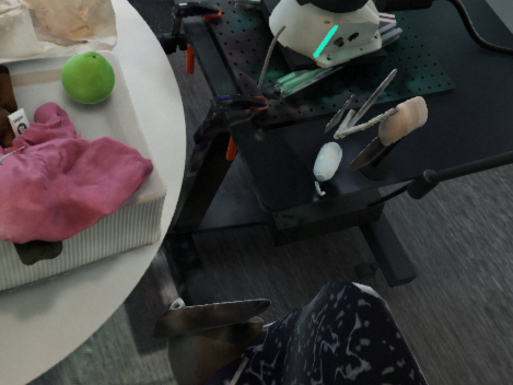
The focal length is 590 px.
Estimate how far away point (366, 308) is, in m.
0.478
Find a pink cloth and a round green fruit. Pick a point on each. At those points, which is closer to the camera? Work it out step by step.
Pink cloth: pixel (24, 188), depth ≈ 69.3 cm
Round green fruit: pixel (89, 74), depth ≈ 82.9 cm
Comparison: 69.3 < 82.9
Closer: pink cloth
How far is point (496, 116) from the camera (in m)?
1.170
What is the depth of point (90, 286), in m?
0.881
